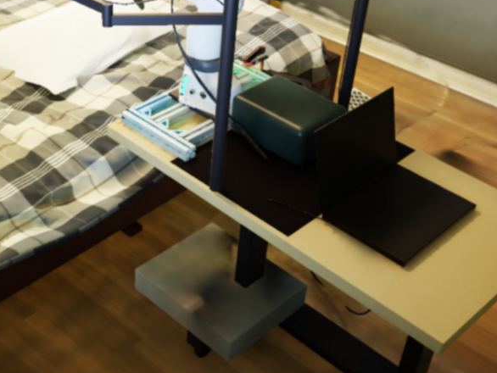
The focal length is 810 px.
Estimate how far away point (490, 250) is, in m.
2.013
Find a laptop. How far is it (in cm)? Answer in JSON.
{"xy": [414, 208], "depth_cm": 211.0}
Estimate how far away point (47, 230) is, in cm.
231.9
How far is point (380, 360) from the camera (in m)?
2.486
